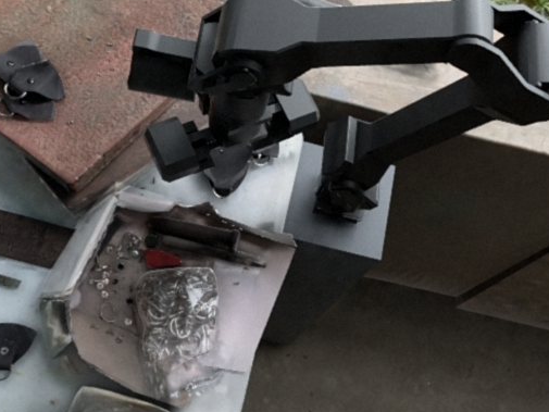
Of the point at (300, 381) and the open tray box at (90, 234), the shallower in depth is the open tray box at (90, 234).
Measured from the camera, the black leather fob at (13, 344) is 29.3 inches away.
The camera sees the point at (370, 263) at a depth of 34.2 inches.
The range from the camera to the point at (342, 128) is 28.3 inches.
Out of the point at (275, 397) and the point at (170, 354), the one further from the camera is the point at (275, 397).
Along the camera's viewing axis, the point at (37, 122) is 30.5 inches out.
